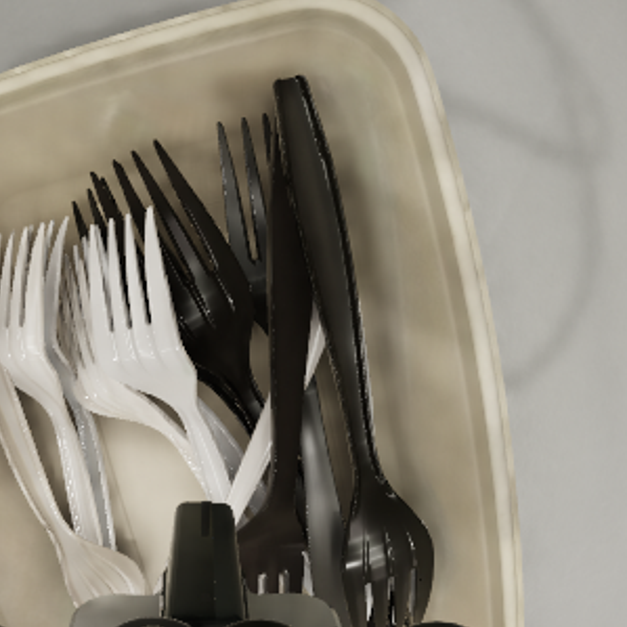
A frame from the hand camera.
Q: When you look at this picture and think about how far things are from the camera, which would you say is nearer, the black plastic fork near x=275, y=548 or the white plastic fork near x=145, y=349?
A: That would be the white plastic fork.
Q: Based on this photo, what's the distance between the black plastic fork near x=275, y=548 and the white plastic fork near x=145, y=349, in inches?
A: They're about 3.1 inches apart.
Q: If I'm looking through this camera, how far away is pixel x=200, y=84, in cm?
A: Approximately 13.6 centimetres.
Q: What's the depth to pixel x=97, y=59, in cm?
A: The camera is 11.5 centimetres from pixel x=97, y=59.
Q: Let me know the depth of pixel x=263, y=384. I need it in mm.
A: Pixel x=263, y=384 sits about 177 millimetres away.
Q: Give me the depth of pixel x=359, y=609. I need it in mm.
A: Estimated at 163 millimetres.
